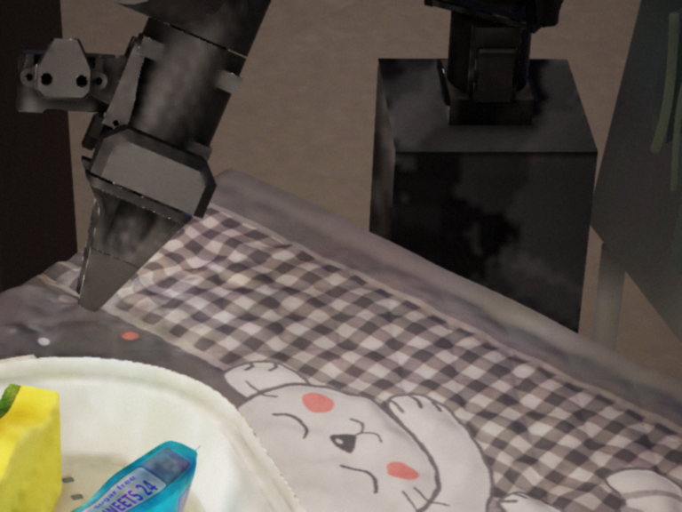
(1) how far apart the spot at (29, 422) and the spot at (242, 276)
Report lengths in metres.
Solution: 0.29 m
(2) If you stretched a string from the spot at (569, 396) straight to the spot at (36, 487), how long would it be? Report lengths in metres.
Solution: 0.33 m
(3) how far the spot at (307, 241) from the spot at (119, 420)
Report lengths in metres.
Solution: 0.25 m
